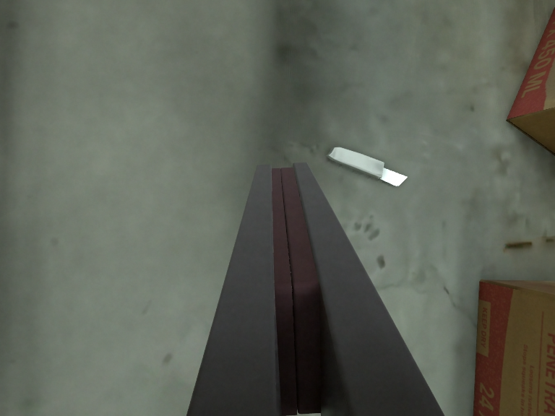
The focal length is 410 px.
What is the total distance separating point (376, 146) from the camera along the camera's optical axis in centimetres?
54.7

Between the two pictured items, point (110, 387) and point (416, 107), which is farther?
point (416, 107)

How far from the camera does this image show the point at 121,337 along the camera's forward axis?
0.457 m

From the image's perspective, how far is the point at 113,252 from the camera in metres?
0.455

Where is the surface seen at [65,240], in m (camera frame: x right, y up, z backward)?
(-0.228, -0.035, -0.441)

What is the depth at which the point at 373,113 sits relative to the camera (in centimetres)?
54.5

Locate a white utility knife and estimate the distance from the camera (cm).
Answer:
(372, 167), 53.3 cm

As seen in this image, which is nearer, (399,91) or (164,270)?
(164,270)

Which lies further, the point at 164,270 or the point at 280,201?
the point at 164,270

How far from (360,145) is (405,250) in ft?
0.511

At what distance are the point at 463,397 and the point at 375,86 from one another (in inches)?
17.89

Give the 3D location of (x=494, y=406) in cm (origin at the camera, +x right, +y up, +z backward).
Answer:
(29.1, -26.7, -55.1)

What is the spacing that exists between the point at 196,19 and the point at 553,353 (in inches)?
22.34

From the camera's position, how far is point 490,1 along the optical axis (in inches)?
23.58

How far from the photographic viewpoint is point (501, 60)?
60.4 cm

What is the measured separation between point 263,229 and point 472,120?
2.015 ft

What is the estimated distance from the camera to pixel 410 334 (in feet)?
1.841

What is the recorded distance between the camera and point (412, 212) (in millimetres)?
562
